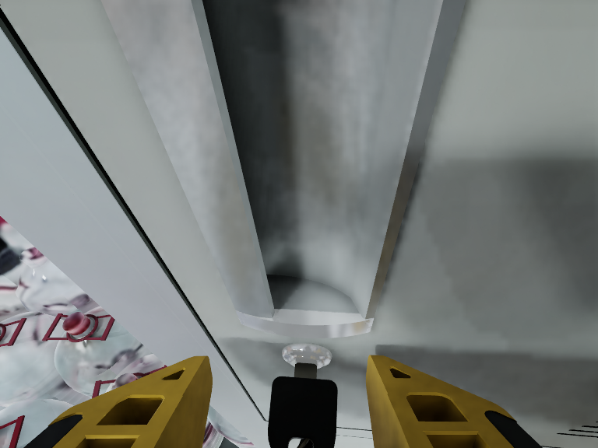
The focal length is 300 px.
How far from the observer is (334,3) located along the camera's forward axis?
0.041m

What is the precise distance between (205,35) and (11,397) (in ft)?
3.999

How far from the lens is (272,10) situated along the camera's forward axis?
0.045 metres

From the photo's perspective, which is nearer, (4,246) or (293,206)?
(293,206)

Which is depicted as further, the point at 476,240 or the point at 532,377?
the point at 532,377

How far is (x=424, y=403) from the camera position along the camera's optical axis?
7.5 cm

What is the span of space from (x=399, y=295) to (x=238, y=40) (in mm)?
67

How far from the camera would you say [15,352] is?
0.817m

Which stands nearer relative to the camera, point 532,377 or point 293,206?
point 293,206

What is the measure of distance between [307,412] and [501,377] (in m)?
0.077

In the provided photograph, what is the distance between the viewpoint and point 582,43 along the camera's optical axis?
0.035 m

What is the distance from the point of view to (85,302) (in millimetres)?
1039

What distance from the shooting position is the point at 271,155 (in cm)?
6.4

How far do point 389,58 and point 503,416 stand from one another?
0.254 feet

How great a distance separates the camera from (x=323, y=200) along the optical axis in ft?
0.226

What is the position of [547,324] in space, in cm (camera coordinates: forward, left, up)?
(8.2, -6.9, -2.8)

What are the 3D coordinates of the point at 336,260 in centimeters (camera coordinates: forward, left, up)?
(8.3, -1.1, -1.0)
